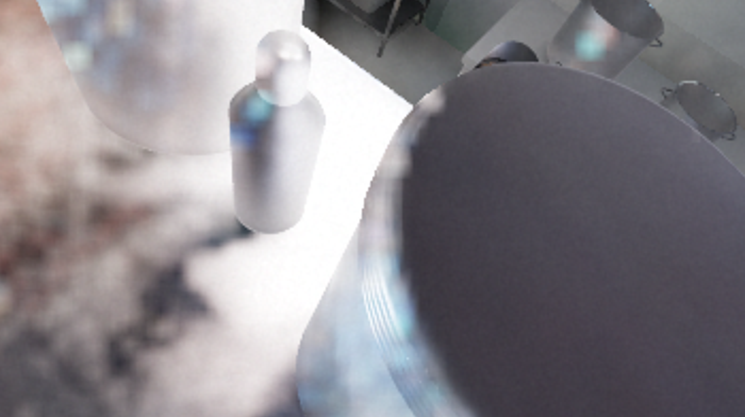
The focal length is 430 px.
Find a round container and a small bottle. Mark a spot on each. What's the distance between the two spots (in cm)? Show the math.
Round container: at (550, 309), depth ≈ 6.6 cm
Small bottle: at (265, 156), depth ≈ 16.3 cm
Offset in the image plane ≈ 7.6 cm
Depth offset = 16.3 - 6.6 = 9.7 cm
Straight-line distance = √(offset in the image plane² + depth offset²) = √(7.6² + 9.7²) = 12.3 cm
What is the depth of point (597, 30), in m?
1.523
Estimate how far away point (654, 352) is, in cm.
6.7
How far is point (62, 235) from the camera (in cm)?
20.2
